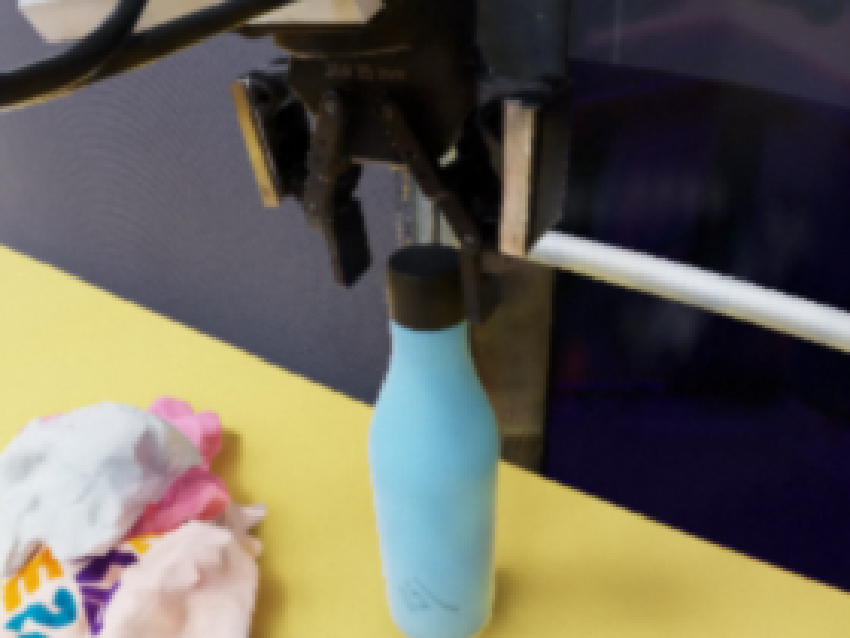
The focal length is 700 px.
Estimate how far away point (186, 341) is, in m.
0.753
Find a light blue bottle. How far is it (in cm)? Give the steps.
Location: (414, 457)
Opposite edges: (374, 486), (497, 481)
Apparent size = sqrt((497 - 374)^2 + (486 - 481)^2) = 123 px
Actual size: about 6.5 cm
Distance = focal length * actual size / apparent size = 700 * 6.5 / 123 = 37.0 cm
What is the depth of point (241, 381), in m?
0.688
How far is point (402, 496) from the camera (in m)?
0.351
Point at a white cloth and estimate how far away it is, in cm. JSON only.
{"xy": [44, 472], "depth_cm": 43.2}
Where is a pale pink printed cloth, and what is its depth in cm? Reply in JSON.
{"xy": [47, 621], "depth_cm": 40.2}
